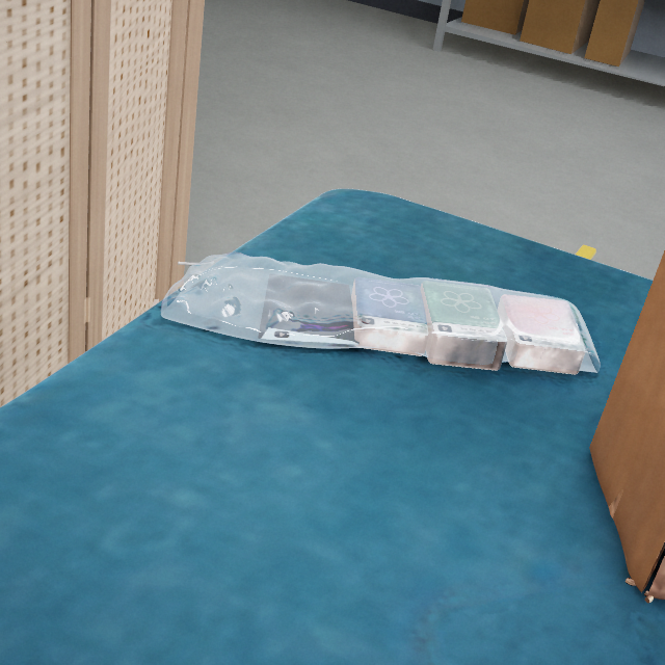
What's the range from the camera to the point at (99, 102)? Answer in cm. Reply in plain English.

Roughly 135.9 cm.

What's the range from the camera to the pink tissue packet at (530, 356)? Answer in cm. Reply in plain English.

Roughly 71.9 cm.

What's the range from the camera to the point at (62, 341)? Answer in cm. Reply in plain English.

Roughly 150.3 cm.

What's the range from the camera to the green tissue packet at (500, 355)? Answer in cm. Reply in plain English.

Roughly 70.9 cm.

